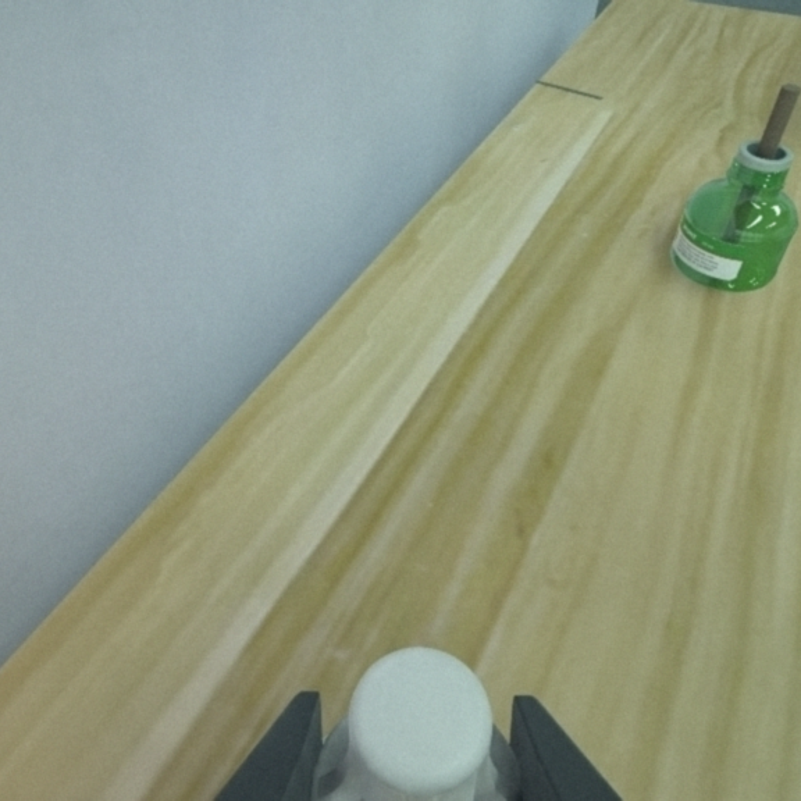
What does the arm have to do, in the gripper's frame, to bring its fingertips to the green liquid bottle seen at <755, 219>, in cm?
Right by 14.3 cm / up by 4.7 cm / forward by 22.8 cm

